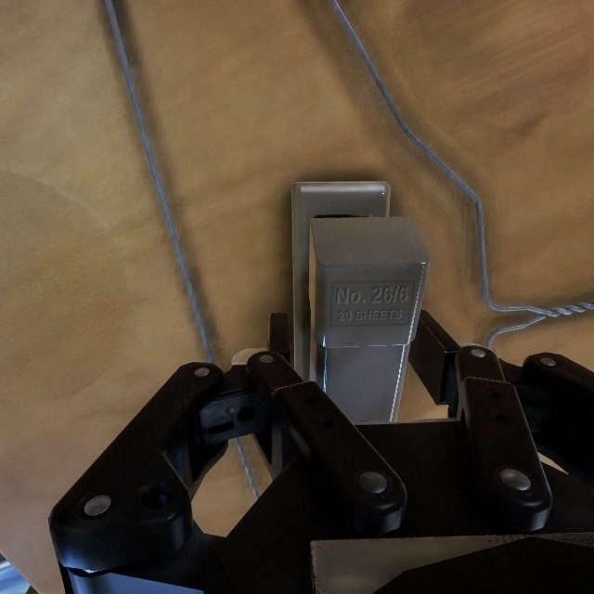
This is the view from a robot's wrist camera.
Prompt: More than 20 cm between the camera and the stapler at (359, 253)? Reply YES or NO.
Response: NO

Prompt: Can you measure the thin wire at (374, 72) to point (338, 464)? (in centimetres)
Response: 13.3

Prompt: distance from camera to the thin wire at (374, 72)? (in centimetres)
Response: 14.7

Prompt: Tell me how far into the scene point (187, 187) sits, measured from the camera. (in centimetres)
Response: 16.2

Prompt: How far does point (164, 529) lie from the point of view of this shot? (in centimetres)
Response: 7.0

